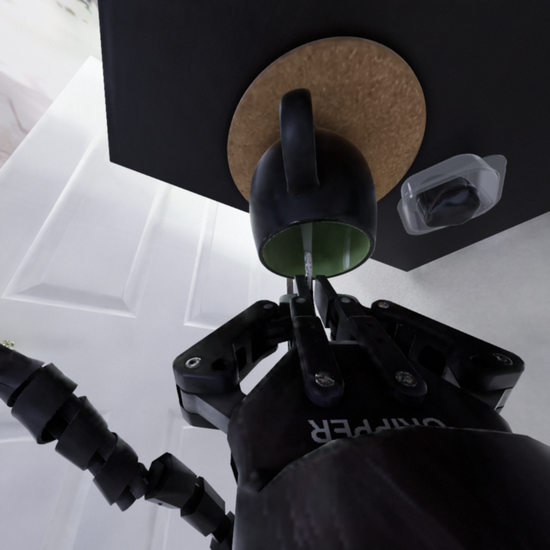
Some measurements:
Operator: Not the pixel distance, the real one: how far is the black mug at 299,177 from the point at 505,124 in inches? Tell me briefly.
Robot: Estimated: 8.5 inches.
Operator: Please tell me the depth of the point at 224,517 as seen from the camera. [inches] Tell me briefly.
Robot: The point at 224,517 sits about 2.9 inches away.
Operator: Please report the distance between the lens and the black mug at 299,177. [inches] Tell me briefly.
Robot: Looks like 5.2 inches.
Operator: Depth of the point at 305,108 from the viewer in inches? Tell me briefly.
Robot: Close to 4.7 inches.
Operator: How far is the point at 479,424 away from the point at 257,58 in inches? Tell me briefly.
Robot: Approximately 9.0 inches.
